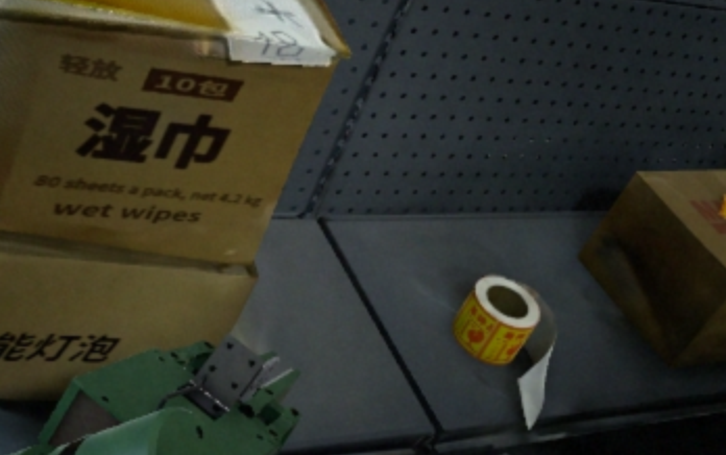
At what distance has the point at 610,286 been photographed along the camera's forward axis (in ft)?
3.700

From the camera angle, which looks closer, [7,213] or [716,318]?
[7,213]

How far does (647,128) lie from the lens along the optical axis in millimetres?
1209

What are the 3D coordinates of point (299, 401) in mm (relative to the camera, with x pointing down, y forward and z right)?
(145, 833, -54)

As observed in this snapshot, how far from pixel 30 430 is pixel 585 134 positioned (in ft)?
2.364

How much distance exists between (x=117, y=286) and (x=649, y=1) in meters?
0.651

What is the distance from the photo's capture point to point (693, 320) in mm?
1043

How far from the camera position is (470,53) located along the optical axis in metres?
0.986

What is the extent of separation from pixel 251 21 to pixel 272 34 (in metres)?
0.015

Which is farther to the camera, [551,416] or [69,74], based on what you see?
[551,416]

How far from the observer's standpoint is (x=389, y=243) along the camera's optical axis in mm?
1050

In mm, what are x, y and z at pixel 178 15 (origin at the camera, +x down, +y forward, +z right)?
(-120, 549, -104)

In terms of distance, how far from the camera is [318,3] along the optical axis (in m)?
0.622

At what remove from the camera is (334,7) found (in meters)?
0.868

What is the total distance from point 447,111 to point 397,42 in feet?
0.421

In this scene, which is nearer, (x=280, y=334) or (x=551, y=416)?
(x=280, y=334)

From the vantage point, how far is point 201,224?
2.166 ft
